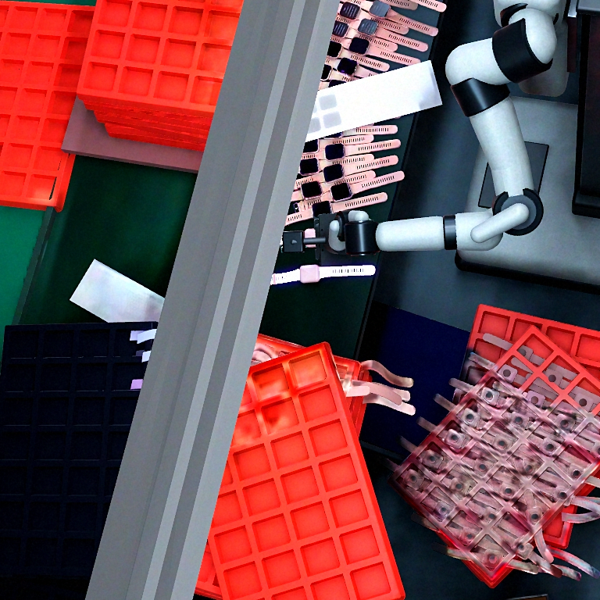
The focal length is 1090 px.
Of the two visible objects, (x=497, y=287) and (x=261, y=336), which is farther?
(x=497, y=287)

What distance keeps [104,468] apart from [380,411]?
2.738 feet

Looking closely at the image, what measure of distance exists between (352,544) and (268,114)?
130.8 centimetres

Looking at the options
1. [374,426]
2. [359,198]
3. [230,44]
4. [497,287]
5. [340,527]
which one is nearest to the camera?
[340,527]

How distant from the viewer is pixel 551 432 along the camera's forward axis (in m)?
2.513

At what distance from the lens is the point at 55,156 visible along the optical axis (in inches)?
99.92

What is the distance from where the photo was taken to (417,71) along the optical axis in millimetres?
2393

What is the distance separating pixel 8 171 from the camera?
2.540 meters

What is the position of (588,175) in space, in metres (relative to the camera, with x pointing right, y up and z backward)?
(0.689, 0.298, -2.613)

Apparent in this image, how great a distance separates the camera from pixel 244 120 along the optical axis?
2.943 ft

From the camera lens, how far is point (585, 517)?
2467mm

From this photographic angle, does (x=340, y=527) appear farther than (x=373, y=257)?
No

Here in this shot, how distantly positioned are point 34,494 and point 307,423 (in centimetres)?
56.6

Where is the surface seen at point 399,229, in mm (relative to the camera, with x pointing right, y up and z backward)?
(180, 128, -1976)

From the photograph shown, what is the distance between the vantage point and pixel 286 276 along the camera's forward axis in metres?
2.344

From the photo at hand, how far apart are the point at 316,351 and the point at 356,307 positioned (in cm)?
20.3

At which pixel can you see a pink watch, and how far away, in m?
(318, 190), 2.368 m

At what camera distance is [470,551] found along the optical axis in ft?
8.155
